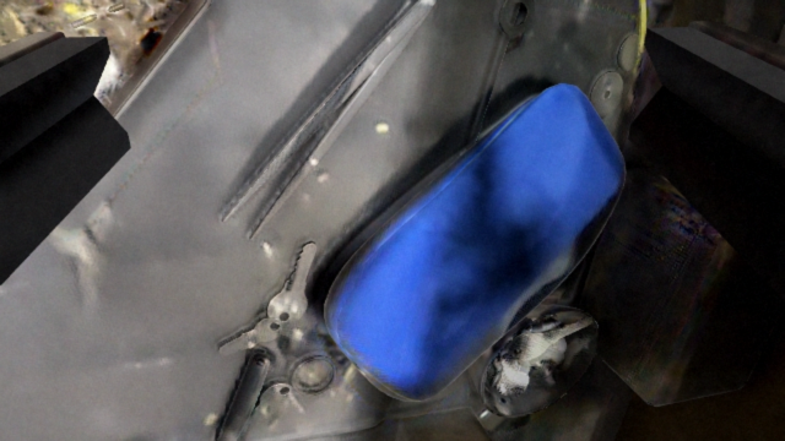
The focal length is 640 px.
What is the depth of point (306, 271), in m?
0.296
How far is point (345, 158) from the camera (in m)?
0.282
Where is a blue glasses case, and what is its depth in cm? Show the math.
Pixel: (439, 317)
Edge pixels: (351, 362), (609, 132)
Size in the image = sqrt((609 - 351)^2 + (362 - 132)^2) = 346 px
True size ≈ 15.9 cm
Distance = focal length * true size / size in the image = 640 * 15.9 / 346 = 29.4 cm
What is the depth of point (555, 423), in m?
0.440
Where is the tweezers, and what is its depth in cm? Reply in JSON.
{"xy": [377, 67], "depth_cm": 26.3}
